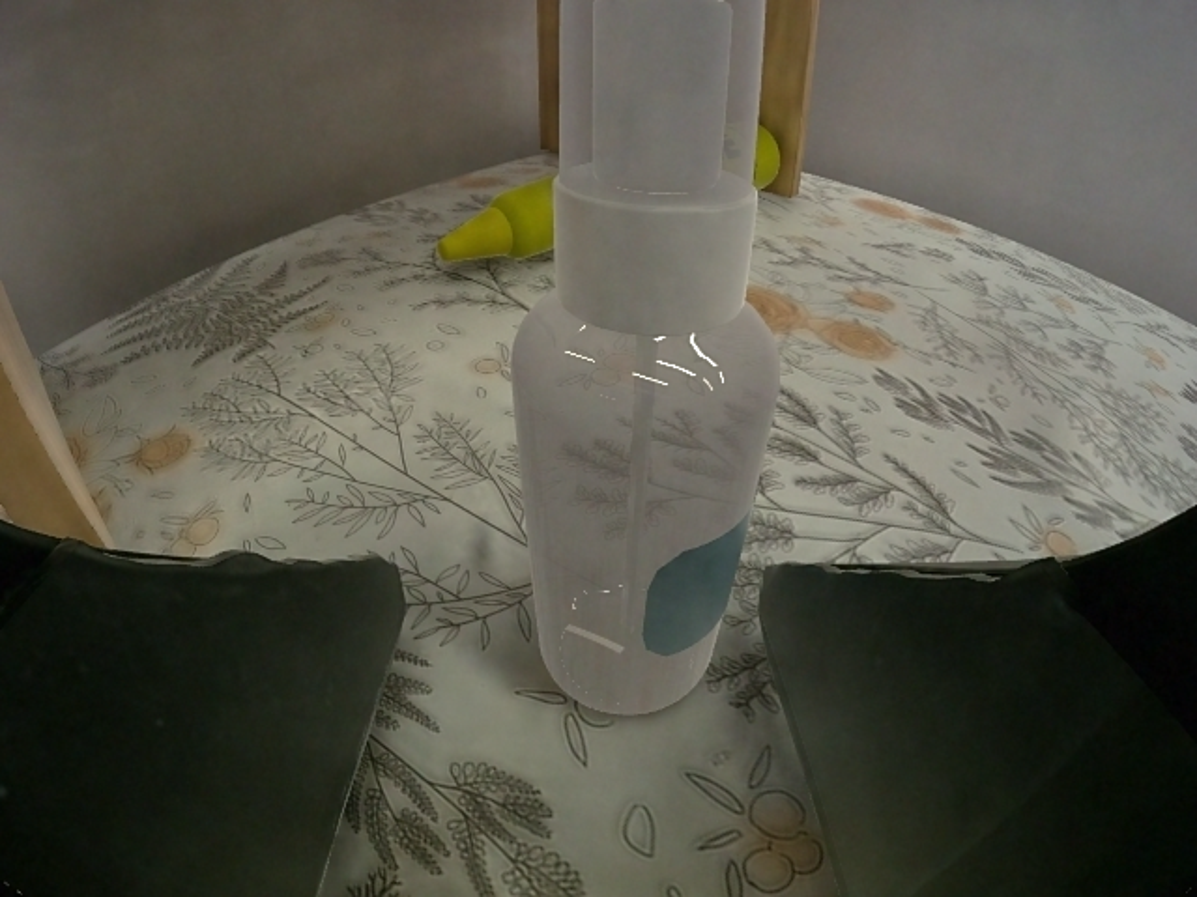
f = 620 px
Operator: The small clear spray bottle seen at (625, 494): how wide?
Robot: Approx. 2.8cm
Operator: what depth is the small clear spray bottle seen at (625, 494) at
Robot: Approx. 6.4cm
